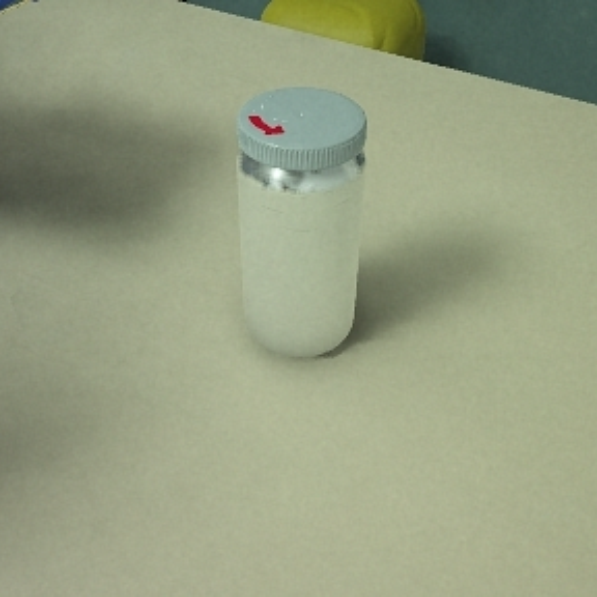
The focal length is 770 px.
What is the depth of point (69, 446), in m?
0.318
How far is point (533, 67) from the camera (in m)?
1.033
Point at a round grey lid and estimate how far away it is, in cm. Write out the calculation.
Location: (291, 141)
Edge pixels: (236, 129), (366, 129)
Apparent size = 366 - 236 = 130 px
Actual size ≈ 5.0 cm
Distance = focal length * actual size / apparent size = 770 * 5.0 / 130 = 29.6 cm
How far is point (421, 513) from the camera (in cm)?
29.8
